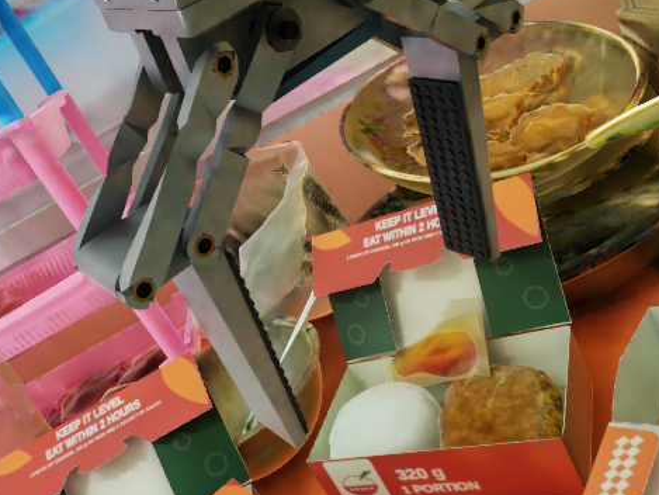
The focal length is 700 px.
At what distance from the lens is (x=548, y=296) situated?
492 millimetres

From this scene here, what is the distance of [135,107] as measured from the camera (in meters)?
0.17

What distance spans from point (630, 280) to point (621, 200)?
0.366 ft

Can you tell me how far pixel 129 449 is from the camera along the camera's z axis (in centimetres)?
51.4

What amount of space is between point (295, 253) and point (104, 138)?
1.261 feet

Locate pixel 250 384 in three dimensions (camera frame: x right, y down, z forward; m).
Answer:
(-0.024, 0.041, 0.208)

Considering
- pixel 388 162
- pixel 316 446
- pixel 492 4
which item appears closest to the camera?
pixel 492 4

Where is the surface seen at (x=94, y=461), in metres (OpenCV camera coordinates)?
(-0.172, 0.157, 0.500)

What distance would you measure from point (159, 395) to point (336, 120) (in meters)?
0.49

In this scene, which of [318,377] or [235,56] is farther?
[318,377]

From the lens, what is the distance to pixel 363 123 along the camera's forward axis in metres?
0.80

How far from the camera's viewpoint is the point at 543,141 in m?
0.69

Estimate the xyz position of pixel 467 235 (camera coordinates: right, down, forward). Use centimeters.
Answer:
(5.1, -0.4, 26.3)

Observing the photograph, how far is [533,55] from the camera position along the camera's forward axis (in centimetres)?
78.7

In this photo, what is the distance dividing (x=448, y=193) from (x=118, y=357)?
68.3 cm

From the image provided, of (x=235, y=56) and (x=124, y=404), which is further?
(x=124, y=404)

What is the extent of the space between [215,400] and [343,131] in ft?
1.02

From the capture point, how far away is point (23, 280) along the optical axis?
80.2cm

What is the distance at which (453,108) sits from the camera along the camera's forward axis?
231 millimetres

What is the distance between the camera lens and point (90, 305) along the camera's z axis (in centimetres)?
65.8

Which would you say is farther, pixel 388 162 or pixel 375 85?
pixel 375 85

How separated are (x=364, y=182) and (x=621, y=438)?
0.59 m

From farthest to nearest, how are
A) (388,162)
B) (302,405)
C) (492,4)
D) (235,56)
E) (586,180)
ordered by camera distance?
(388,162) > (586,180) > (302,405) > (492,4) > (235,56)
